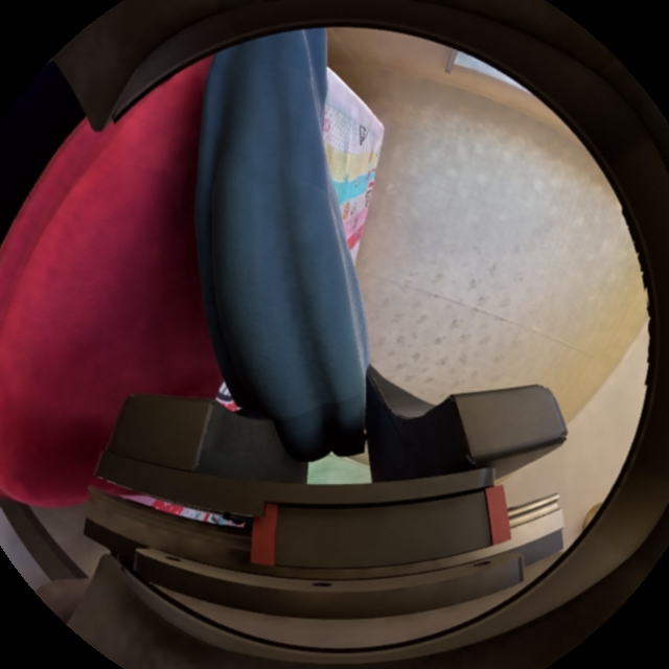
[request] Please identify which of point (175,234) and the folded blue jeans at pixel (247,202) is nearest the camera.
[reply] It looks like the folded blue jeans at pixel (247,202) is nearer.
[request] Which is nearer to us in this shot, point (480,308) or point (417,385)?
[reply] Pretty sure it's point (480,308).
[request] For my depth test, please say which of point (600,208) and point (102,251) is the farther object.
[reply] It would be point (600,208).
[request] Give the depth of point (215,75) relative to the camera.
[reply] Its depth is about 6.4cm.
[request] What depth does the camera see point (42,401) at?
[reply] That's 6.5cm.
